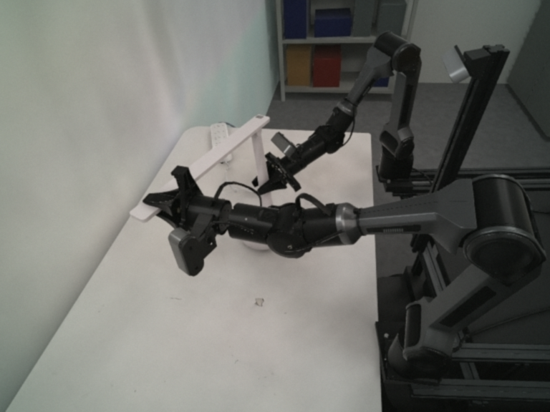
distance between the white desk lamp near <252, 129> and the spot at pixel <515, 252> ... 21 in.
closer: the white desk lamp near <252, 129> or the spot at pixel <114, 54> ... The white desk lamp near <252, 129>.
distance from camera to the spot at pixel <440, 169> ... 28 in.
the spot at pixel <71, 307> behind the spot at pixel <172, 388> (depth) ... 6 in.
